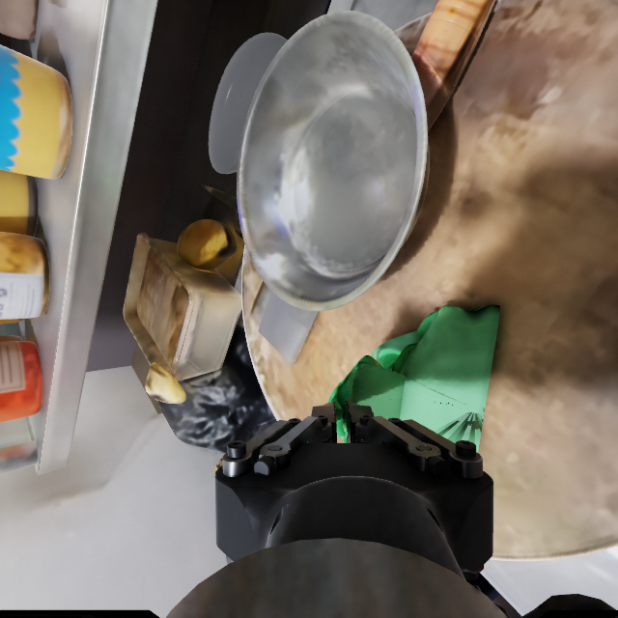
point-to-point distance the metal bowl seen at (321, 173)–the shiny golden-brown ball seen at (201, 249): 0.259 m
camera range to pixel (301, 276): 0.311 m
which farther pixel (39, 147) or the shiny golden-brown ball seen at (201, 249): the shiny golden-brown ball seen at (201, 249)
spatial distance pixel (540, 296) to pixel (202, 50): 0.656 m
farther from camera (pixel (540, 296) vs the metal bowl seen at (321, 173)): the metal bowl seen at (321, 173)
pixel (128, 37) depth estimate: 0.229 m
